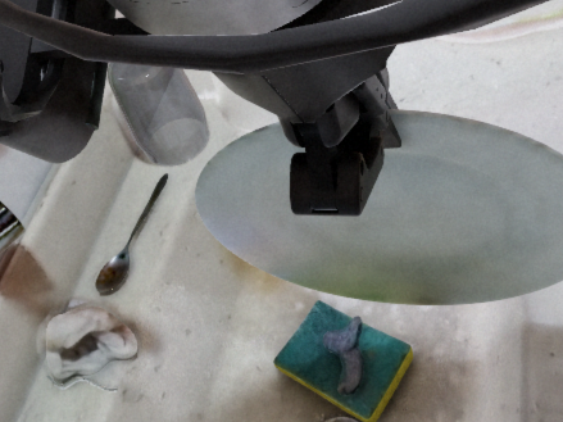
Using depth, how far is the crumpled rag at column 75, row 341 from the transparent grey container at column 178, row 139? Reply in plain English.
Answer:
Best guess: 23.1 centimeters.
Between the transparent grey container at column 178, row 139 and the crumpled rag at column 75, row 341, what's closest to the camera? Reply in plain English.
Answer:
That would be the crumpled rag.
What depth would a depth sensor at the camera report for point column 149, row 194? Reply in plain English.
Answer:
Approximately 76.3 centimeters.
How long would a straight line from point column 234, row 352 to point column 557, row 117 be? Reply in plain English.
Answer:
Approximately 38.4 centimeters.
